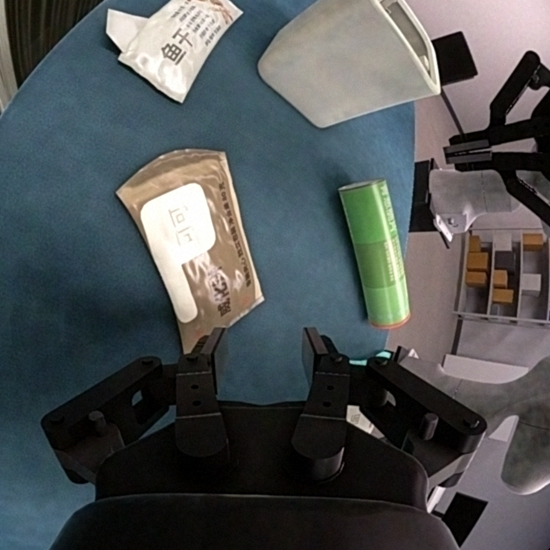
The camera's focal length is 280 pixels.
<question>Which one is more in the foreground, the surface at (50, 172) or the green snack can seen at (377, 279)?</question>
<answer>The surface at (50, 172).</answer>
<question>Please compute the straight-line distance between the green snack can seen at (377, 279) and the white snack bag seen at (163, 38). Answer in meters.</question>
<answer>0.376 metres.</answer>
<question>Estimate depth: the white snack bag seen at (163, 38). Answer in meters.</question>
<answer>0.178 metres.</answer>
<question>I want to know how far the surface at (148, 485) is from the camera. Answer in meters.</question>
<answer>0.045 metres.</answer>
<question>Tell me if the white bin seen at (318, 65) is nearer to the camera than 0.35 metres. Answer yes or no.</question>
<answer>Yes.</answer>
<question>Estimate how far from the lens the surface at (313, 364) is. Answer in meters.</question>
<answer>0.119 metres.</answer>
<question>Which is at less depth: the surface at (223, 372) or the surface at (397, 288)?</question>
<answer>The surface at (223, 372).</answer>
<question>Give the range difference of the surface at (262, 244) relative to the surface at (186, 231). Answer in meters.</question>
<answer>0.076 metres.</answer>
